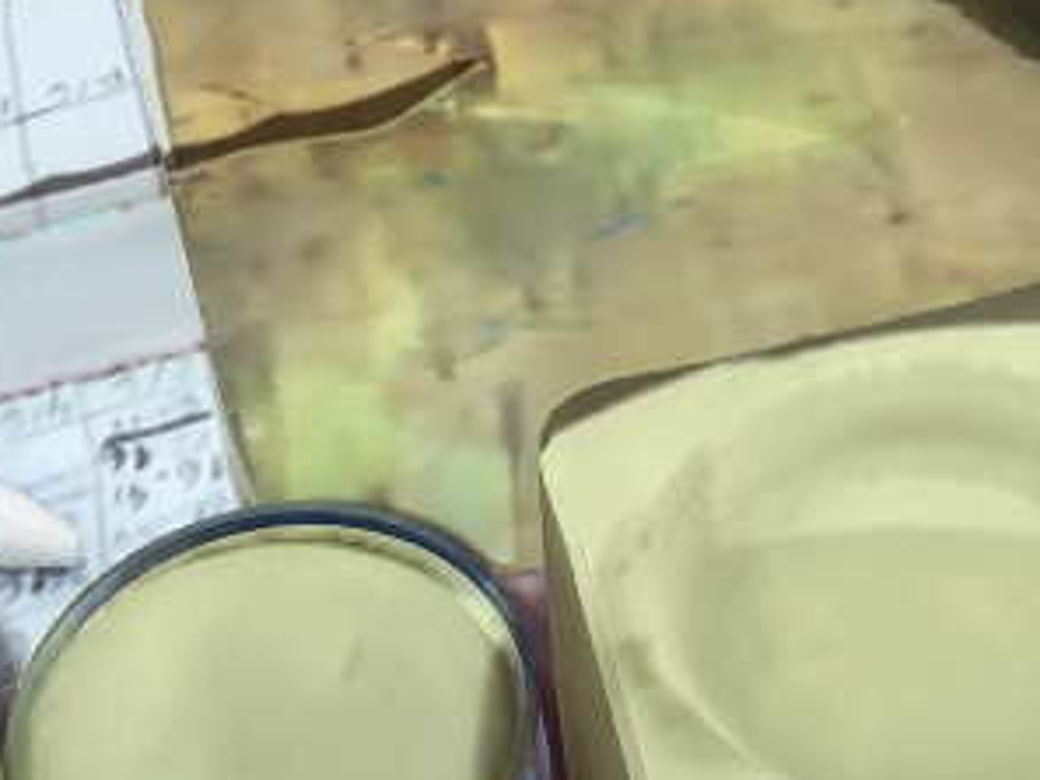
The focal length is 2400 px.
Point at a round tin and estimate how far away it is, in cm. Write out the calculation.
Location: (197, 711)
Edges: (3, 748), (546, 748)
Size in the image = 546 − 3 = 543 px
Actual size ≈ 7.6 cm
Depth = focal length × actual size ÷ size in the image = 2400 × 7.6 ÷ 543 = 33.6 cm
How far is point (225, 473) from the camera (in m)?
0.390
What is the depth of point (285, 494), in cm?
39.0
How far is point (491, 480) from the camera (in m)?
0.392
